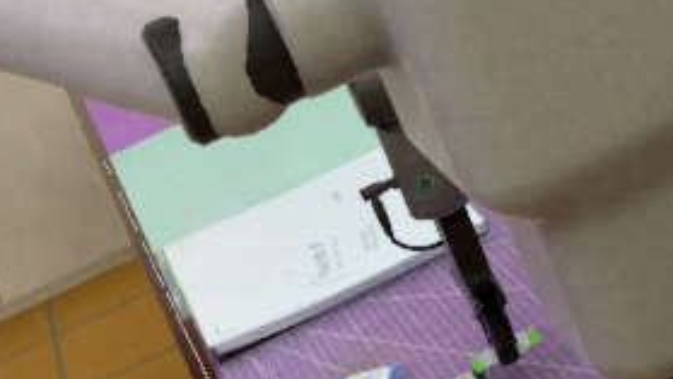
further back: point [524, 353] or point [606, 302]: point [524, 353]
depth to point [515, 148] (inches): 42.0
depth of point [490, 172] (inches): 42.4
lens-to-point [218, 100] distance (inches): 42.5
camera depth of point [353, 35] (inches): 42.7
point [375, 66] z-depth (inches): 43.9
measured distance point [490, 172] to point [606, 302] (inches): 5.3
